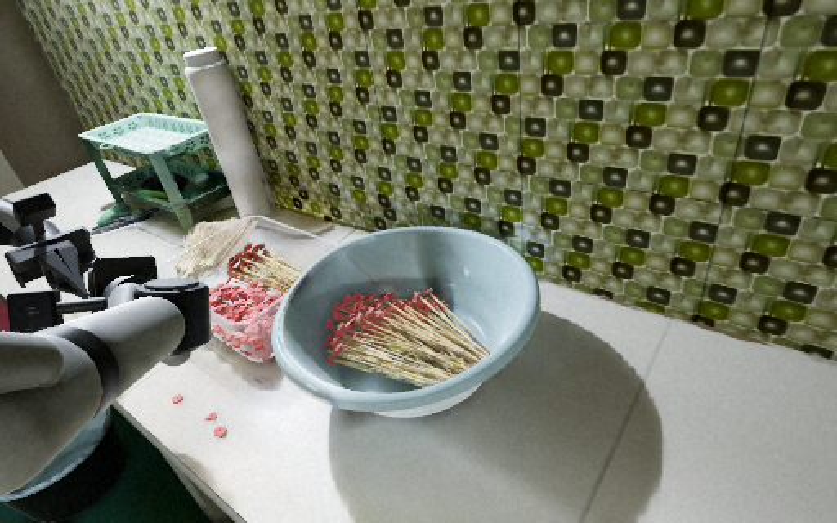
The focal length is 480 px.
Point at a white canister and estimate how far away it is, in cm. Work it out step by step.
Pixel: (216, 120)
Opposite edges: (214, 146), (250, 134)
Span in pixels = √((250 - 214)² + (146 - 134)²) = 38 px
Actual span ≈ 7.6 cm
Distance = focal length · actual span / span in pixels = 480 · 7.6 / 38 = 96.0 cm
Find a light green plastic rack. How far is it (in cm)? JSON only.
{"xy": [146, 128], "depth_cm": 128.0}
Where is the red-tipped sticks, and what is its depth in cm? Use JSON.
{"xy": [389, 326], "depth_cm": 68.6}
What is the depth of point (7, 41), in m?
1.676
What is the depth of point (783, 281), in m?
0.563
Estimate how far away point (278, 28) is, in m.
0.831
